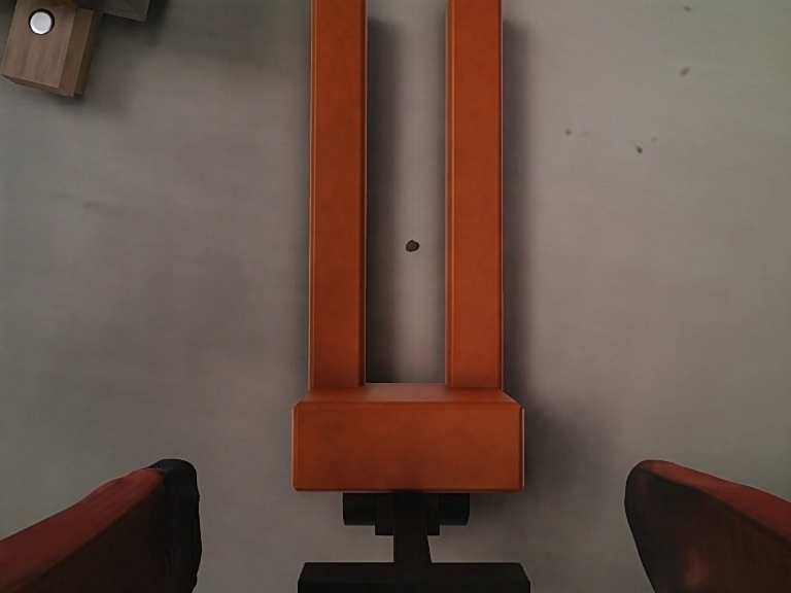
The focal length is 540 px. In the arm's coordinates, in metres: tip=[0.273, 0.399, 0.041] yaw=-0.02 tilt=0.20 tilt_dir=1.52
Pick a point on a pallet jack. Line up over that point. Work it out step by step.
Pallet jack: pixel (374, 452)
Where the gripper would land: (419, 458)
Gap right in the picture ≈ -0.011 m
Gap up in the picture ≈ 0.002 m
Picture right, in the arm's axes = (cos(yaw), sin(yaw)) = (cos(-0.02), sin(-0.02)) = (1.000, -0.020)
Picture up, in the arm's axes = (-sin(yaw), cos(yaw)) = (0.020, 1.000)
Move = gap right × picture right + gap up × picture up = -0.011 × (1.000, -0.020) + 0.002 × (0.020, 1.000) = (-0.011, 0.002) m
New position = tip + move = (0.273, 0.399) + (-0.011, 0.002) = (0.262, 0.401) m
Length of the move = √((-0.011)² + 0.002²) = 0.011 m
Lined up already (within 0.02 m)? 0.011 < 0.02, so yes
